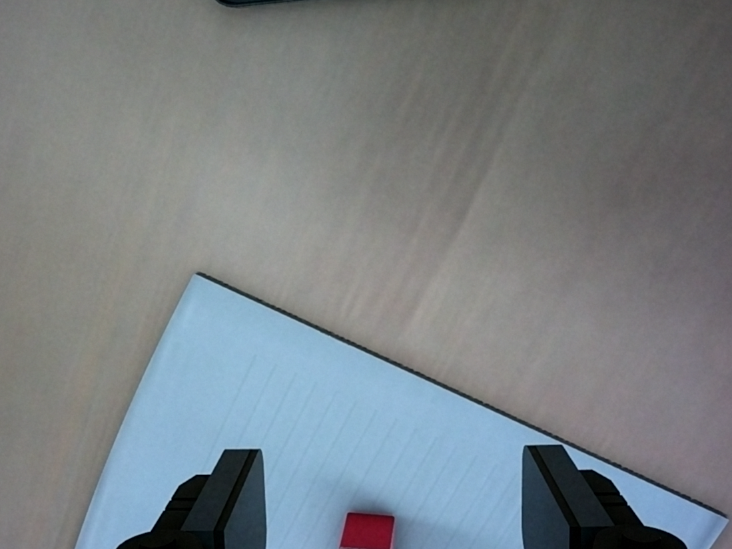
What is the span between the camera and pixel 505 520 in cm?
30.6

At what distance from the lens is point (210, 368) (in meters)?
0.301

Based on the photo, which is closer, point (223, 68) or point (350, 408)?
point (223, 68)

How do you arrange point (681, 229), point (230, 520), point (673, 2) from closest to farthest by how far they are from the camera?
point (230, 520), point (673, 2), point (681, 229)

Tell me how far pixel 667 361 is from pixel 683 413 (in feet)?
0.069

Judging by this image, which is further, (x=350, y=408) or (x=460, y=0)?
(x=350, y=408)

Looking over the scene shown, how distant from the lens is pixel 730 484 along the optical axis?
295mm

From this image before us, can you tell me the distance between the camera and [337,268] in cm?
28.7

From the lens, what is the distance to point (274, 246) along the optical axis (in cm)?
28.7

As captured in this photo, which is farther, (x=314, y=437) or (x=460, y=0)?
(x=314, y=437)

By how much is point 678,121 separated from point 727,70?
20 millimetres

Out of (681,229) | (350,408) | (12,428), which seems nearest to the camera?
(681,229)

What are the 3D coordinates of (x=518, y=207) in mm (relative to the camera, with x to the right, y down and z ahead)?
(50, -22, 273)

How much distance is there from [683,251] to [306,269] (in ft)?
0.414

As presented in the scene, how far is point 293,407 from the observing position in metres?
0.302

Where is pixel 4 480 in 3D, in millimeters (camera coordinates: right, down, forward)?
(-147, 84, 331)

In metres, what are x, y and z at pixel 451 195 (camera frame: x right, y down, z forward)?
(0.028, -0.026, 0.275)

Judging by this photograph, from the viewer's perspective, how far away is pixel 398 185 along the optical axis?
0.276 metres

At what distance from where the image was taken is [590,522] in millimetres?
121

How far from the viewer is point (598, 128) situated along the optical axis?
0.263 m

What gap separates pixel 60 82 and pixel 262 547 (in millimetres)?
189

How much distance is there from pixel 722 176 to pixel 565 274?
5.7cm

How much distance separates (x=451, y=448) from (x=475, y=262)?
0.070 metres
